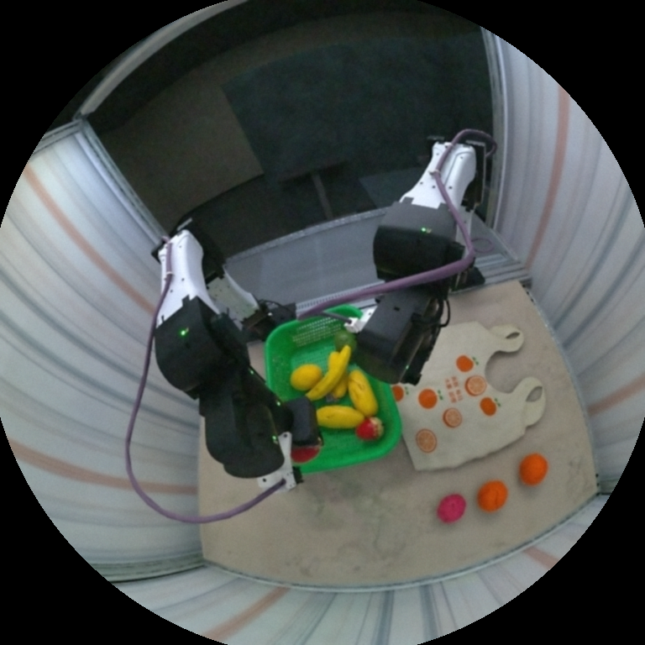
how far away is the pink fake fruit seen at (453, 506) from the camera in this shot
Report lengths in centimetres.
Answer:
approx. 29.5 centimeters
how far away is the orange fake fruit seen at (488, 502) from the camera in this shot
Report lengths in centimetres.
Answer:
approx. 26.6 centimeters
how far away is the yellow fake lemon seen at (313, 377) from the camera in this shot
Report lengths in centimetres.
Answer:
approx. 55.2 centimeters
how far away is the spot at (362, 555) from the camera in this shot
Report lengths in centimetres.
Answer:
approx. 31.8 centimeters
